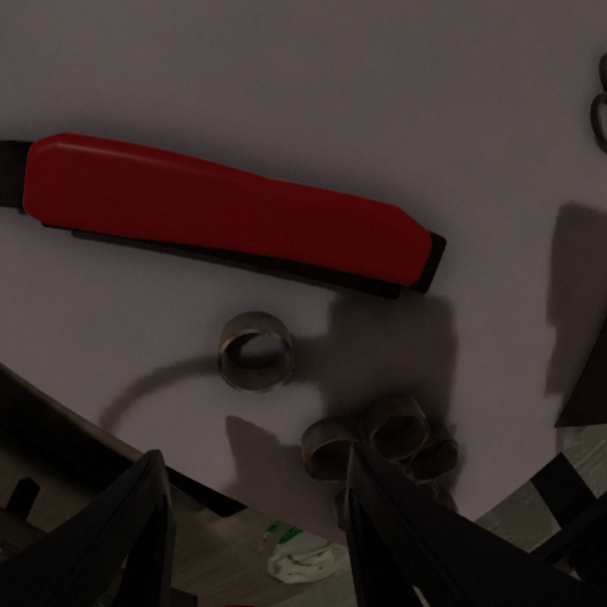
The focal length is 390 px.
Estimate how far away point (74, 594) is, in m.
0.043
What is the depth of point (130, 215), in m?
0.100
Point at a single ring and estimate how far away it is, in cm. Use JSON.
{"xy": [273, 376], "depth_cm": 13.7}
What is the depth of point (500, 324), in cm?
14.2
